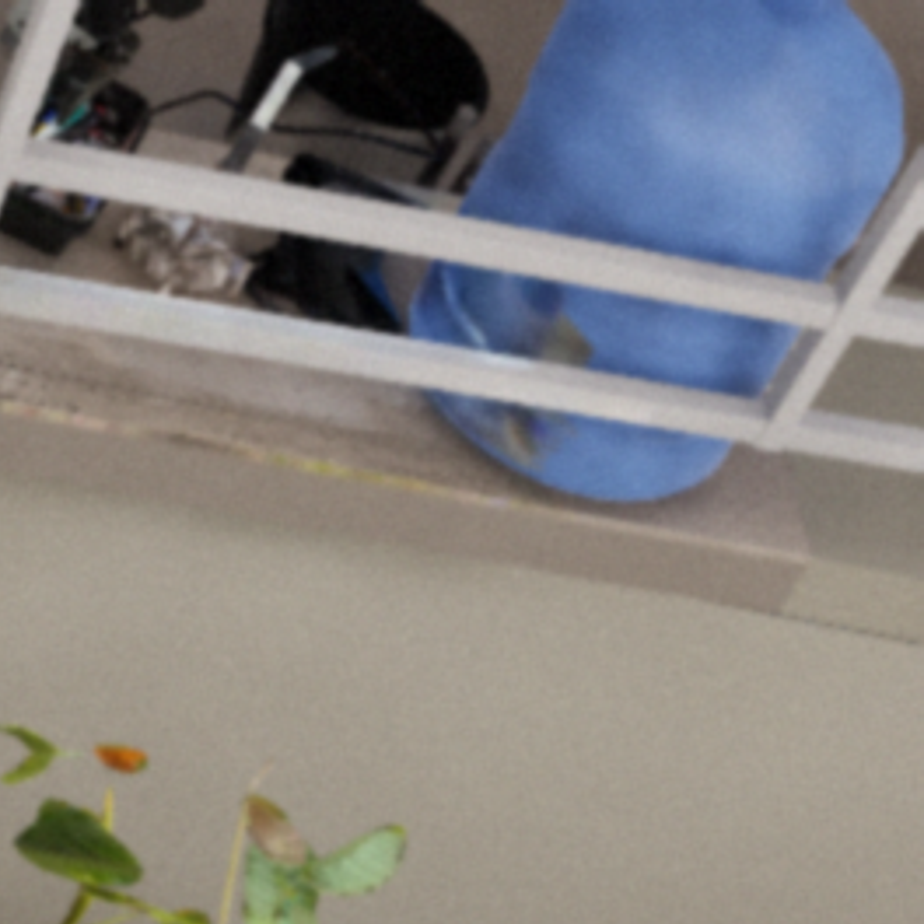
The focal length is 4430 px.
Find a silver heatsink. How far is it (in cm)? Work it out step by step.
Position in the image: (162, 225)
Opposite edges: (115, 241), (251, 267)
Size in pixels = √((251 - 115)² + (267 - 241)²) = 138 px
Actual size ≈ 11.3 cm
Distance from the camera = focal length · actual size / size in pixels = 4430 · 11.3 / 138 = 362.7 cm
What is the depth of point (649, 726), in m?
3.77
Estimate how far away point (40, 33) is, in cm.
311.5
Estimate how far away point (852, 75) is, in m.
3.38
